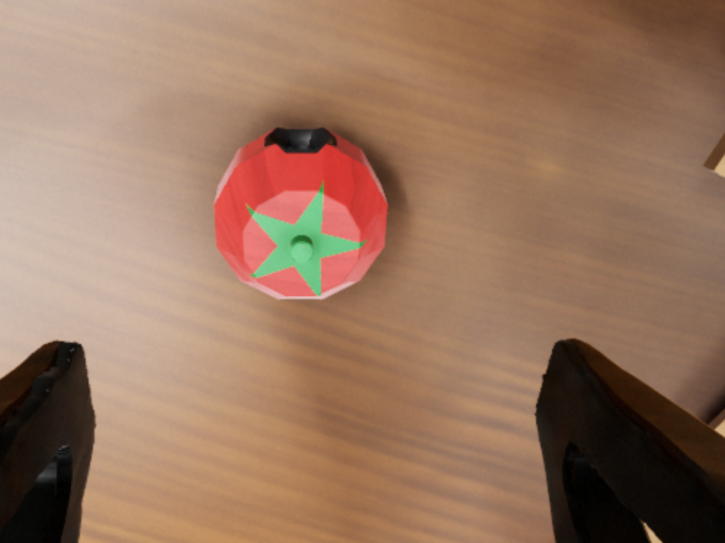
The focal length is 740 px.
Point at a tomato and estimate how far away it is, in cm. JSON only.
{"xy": [276, 244], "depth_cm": 13.9}
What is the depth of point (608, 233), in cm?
16.9
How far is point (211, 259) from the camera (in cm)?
17.2
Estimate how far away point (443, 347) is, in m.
0.185
